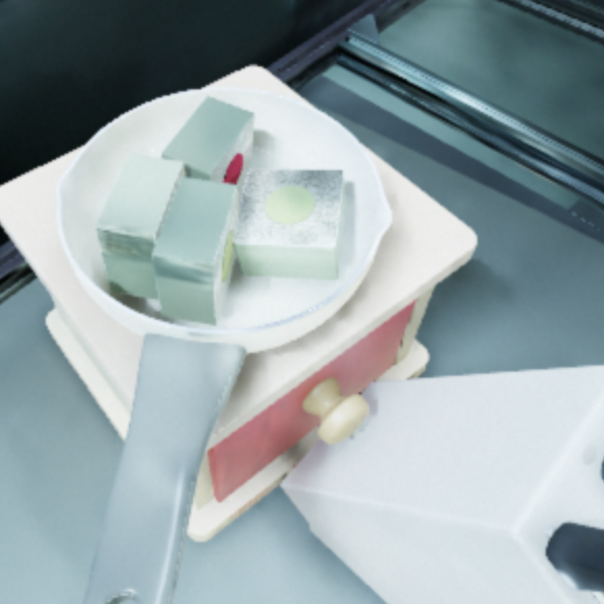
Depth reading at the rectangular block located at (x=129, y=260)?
0.222 meters.
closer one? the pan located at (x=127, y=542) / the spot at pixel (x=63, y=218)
The pan located at (x=127, y=542).
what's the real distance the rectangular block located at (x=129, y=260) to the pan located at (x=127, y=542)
0.093 meters.
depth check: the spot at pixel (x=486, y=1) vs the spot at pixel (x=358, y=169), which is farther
The spot at pixel (x=486, y=1).
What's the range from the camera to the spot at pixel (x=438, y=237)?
0.273 meters.
